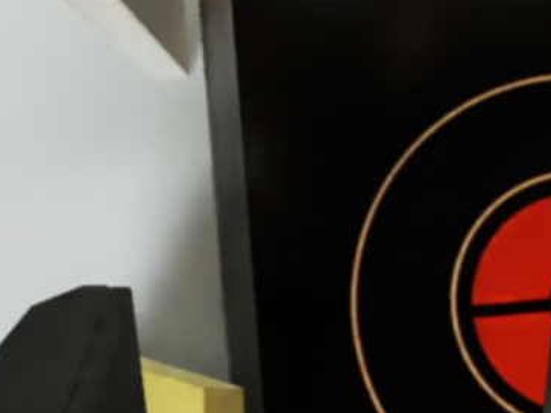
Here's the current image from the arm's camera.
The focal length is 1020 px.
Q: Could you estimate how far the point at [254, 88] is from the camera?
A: ~242 mm
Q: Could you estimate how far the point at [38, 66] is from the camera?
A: ~250 mm
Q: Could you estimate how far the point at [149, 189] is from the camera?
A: ~246 mm
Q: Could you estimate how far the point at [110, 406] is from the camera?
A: ~111 mm
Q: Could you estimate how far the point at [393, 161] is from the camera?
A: ~238 mm
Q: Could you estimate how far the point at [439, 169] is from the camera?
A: ~237 mm
